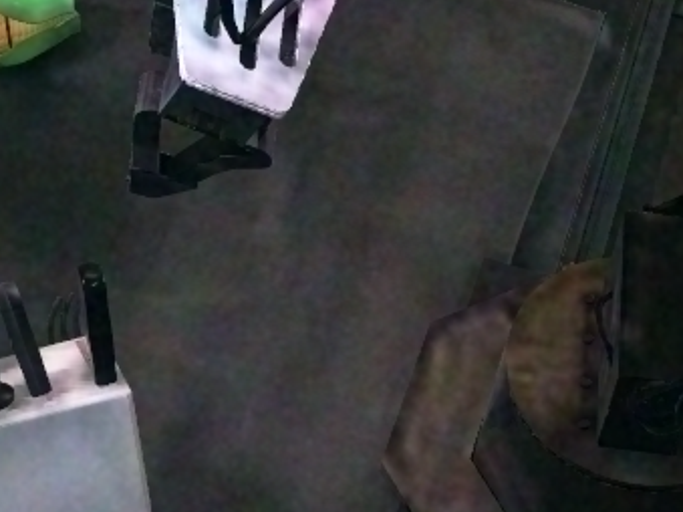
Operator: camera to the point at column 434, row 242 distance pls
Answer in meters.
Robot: 1.25
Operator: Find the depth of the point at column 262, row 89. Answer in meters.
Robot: 0.84
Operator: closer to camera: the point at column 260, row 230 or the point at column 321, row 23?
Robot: point at column 321, row 23
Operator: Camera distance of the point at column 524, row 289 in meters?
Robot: 1.20
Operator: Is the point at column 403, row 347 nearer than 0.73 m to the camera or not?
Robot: No
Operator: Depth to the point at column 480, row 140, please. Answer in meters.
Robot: 1.29
